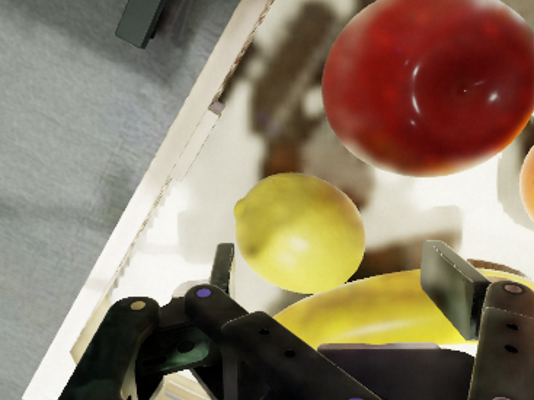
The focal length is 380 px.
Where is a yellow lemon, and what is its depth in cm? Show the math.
Location: (269, 232)
Endpoints: (234, 233), (365, 233)
Size in pixels = 365 - 234 = 131 px
Actual size ≈ 5.7 cm
Distance from the camera = focal length * actual size / size in pixels = 380 * 5.7 / 131 = 16.5 cm
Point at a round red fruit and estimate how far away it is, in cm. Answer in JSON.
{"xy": [421, 95], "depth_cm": 12.1}
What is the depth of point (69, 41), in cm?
88.8
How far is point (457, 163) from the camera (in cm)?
13.2
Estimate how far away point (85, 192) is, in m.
0.986
